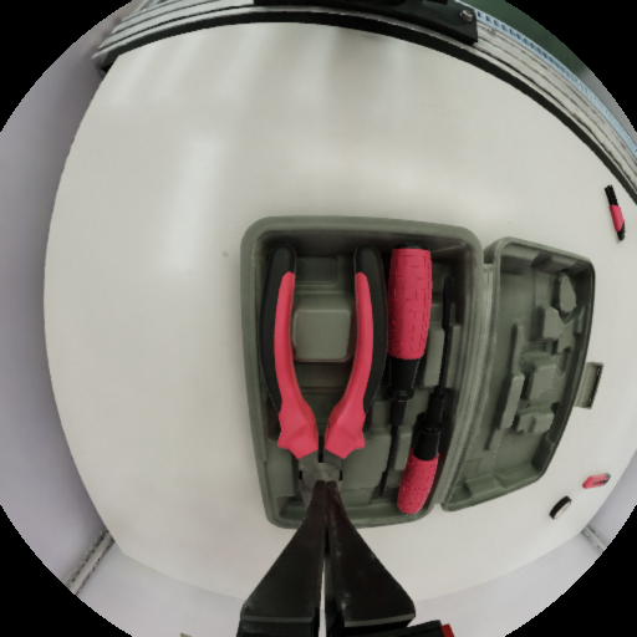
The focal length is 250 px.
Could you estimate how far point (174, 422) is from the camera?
5.95 inches

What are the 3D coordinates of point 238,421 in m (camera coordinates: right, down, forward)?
(-0.052, 0.066, 0.150)

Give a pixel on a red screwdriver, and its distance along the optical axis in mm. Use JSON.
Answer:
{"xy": [411, 284], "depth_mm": 109}

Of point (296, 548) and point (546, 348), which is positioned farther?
point (546, 348)

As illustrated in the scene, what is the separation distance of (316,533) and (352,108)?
0.22 m

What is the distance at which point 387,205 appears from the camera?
129 millimetres

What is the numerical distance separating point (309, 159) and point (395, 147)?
5.2cm

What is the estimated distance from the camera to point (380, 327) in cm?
11.2

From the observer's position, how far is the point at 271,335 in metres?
0.11

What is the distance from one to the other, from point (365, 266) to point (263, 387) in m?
0.08

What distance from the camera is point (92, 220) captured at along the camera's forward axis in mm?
128

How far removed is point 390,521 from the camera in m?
0.14

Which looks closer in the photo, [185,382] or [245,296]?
[245,296]

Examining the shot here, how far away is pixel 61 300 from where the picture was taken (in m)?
0.14

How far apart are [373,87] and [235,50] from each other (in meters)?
0.11

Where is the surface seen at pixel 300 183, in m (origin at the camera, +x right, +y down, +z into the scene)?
(-0.010, -0.075, 0.127)

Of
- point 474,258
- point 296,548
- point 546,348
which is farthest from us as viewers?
point 546,348

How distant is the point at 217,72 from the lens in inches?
4.38
